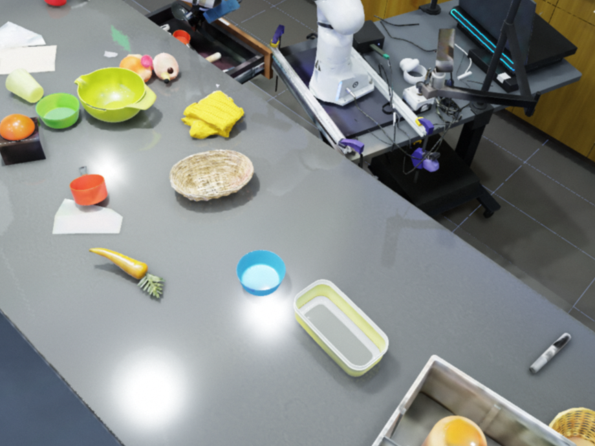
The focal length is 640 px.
**How far back from the lens is the green round bowl at [68, 114]? (in feet)**
6.3 feet.

**Would the yellow rectangular container at [356, 340] be farther from the viewpoint than the yellow cloth at [207, 110]? Reply YES or NO.**
NO.

**how far is the black box at [17, 135] from the yellow cloth at [207, 110] in real life
(in feet)**
1.7 feet.

**How far does the camera sit from the lime green bowl at [108, 87]? (in feet)**
6.5 feet.

**How much distance separates the camera from the white paper at [85, 219]? (in feet)**
5.5 feet.

